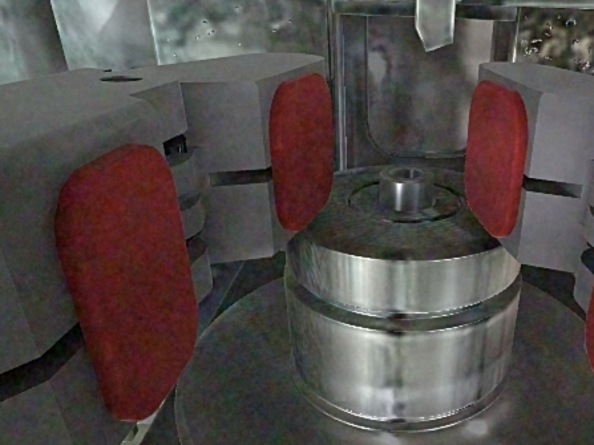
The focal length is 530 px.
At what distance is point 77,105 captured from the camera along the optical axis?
7.3cm

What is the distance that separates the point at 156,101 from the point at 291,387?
0.338 ft

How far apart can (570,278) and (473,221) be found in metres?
0.118

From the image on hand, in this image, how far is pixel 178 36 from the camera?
22.0 centimetres

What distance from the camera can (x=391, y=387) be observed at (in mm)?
134

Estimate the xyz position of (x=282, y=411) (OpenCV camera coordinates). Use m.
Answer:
(-0.002, 0.054, 0.152)

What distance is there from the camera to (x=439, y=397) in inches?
5.30

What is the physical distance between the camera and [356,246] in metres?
0.125

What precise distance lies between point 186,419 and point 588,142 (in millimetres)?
126

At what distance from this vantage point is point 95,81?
8.9 cm

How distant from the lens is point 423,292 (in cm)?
12.3

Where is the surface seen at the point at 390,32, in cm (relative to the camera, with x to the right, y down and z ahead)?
(6.1, -11.5, 33.3)

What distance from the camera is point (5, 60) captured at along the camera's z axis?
27.06 inches

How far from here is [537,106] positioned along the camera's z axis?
0.091 meters

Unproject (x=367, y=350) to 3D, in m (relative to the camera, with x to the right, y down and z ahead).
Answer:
(0.019, 0.033, 0.132)

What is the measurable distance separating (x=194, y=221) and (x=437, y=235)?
0.193ft
